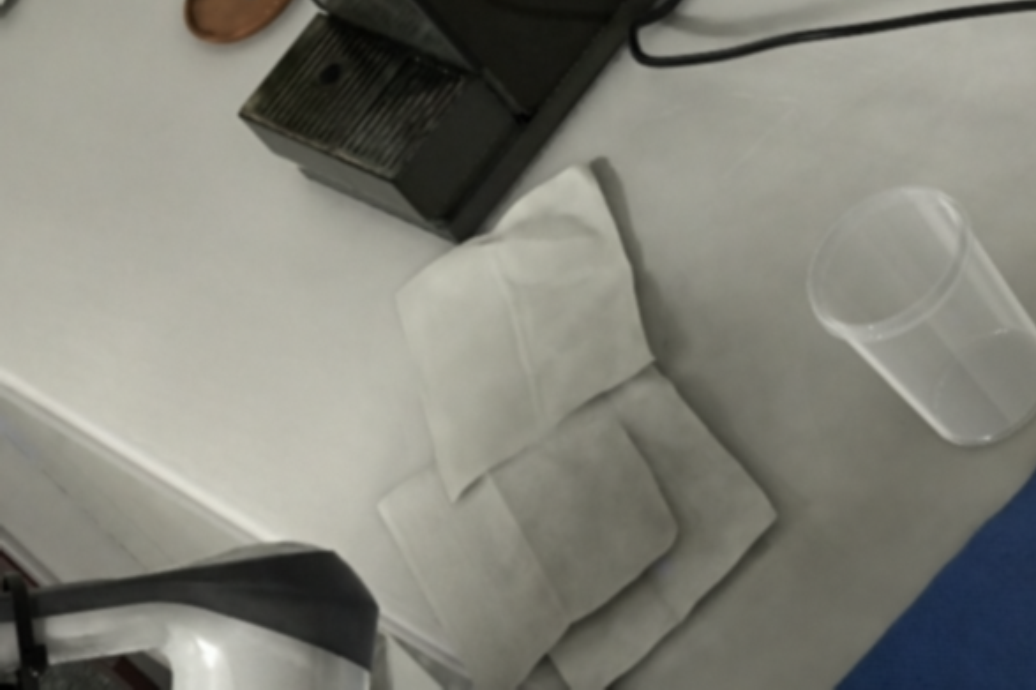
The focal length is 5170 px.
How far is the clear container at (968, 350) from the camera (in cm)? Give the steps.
Physical span ≈ 8.8 cm
Opposite edges: (879, 373), (991, 261)
Span in pixels = √((991 − 879)² + (373 − 261)²) = 158 px
Depth = focal length × physical span / span in pixels = 5170 × 8.8 / 158 = 287.9 cm
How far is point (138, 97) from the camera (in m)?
3.516
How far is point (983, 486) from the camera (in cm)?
288.5
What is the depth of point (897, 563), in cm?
288.2
